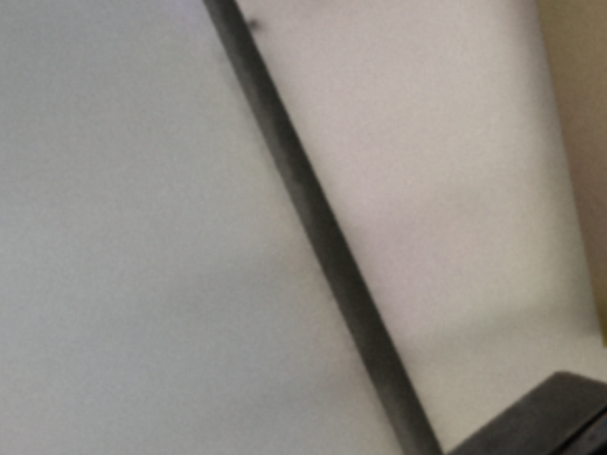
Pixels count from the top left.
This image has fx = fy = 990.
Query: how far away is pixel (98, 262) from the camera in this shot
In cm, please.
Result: Roughly 32.8 centimetres.
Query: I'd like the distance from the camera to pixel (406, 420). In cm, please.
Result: Around 33.5 centimetres.
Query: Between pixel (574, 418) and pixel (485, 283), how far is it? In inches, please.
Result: 7.5 inches
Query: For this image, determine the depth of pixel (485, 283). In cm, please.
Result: About 29.9 centimetres from the camera.
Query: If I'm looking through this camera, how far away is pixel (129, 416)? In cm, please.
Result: 33.9 centimetres, roughly.
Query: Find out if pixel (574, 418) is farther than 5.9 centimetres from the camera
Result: Yes.
